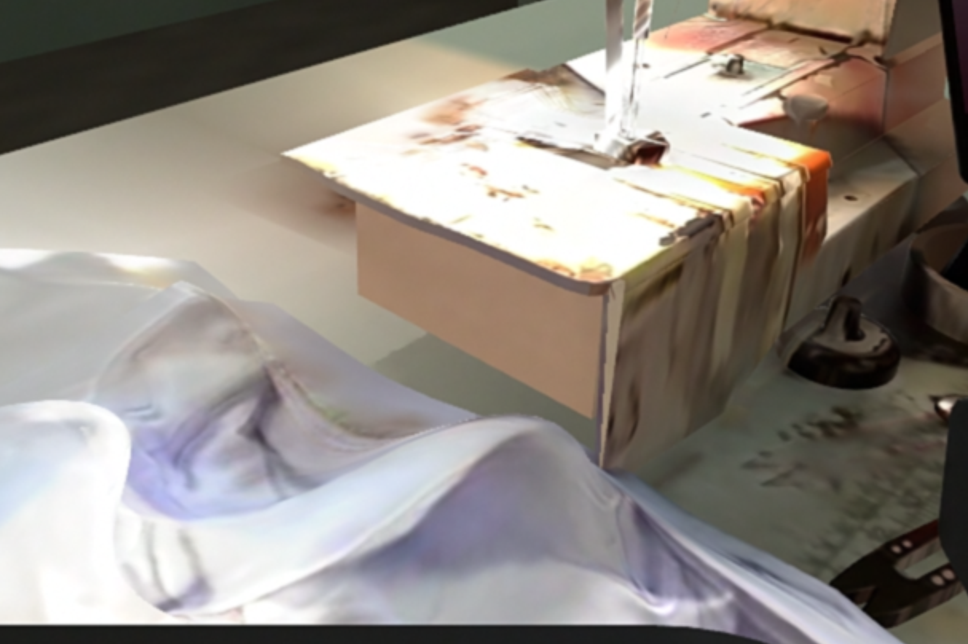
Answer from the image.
Q: Approach-axis distance from fingertips to point 426,480, please. (in cm)
A: 18.5
Q: Say whether the arm needs to shift left or right to align with point 727,96.
A: right
Q: Could you estimate how far point 409,477 is from the fingertips of the gripper (cm)?
A: 20.6
Q: How far into the scene is point 727,96, counting from the camera (cm)?
A: 44.7
